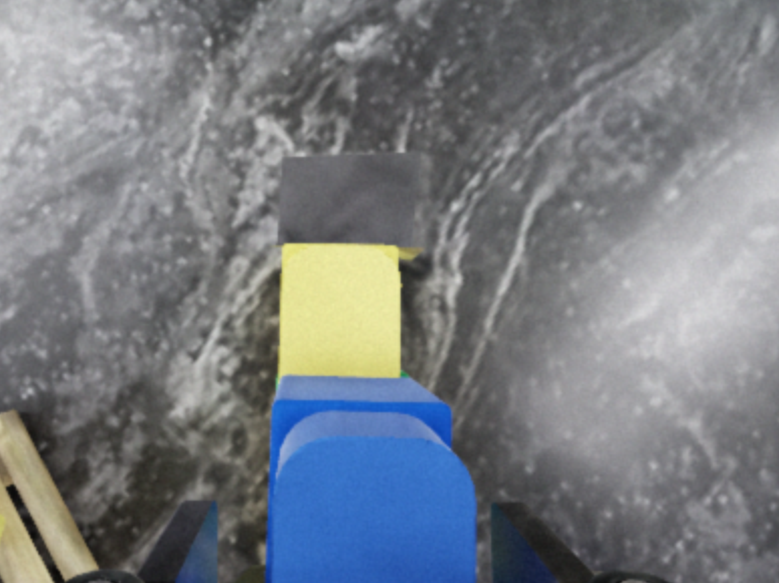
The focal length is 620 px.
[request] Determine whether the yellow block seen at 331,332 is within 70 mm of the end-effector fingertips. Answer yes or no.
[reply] yes
